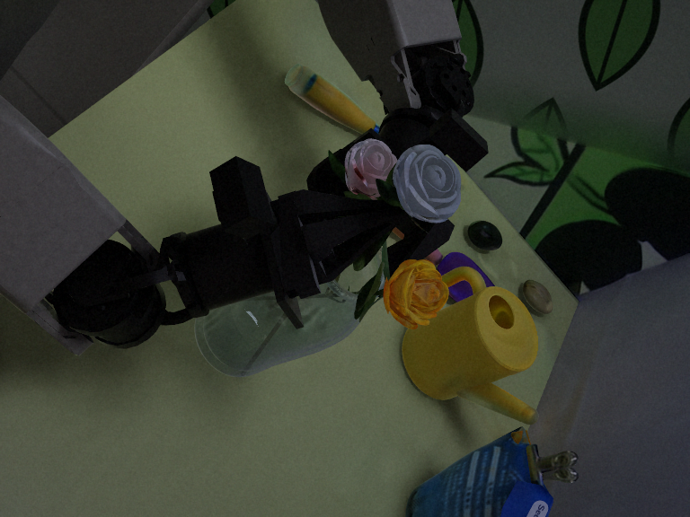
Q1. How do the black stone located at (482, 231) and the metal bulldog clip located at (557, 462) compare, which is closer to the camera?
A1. metal bulldog clip

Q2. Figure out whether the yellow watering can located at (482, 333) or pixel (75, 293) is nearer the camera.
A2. pixel (75, 293)

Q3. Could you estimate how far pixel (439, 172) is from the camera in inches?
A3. 23.8

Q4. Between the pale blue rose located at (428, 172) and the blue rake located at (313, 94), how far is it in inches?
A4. 18.7

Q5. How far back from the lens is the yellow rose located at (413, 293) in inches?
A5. 26.1

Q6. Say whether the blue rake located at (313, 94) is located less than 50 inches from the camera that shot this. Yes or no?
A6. Yes

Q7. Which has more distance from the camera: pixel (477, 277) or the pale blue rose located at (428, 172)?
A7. pixel (477, 277)

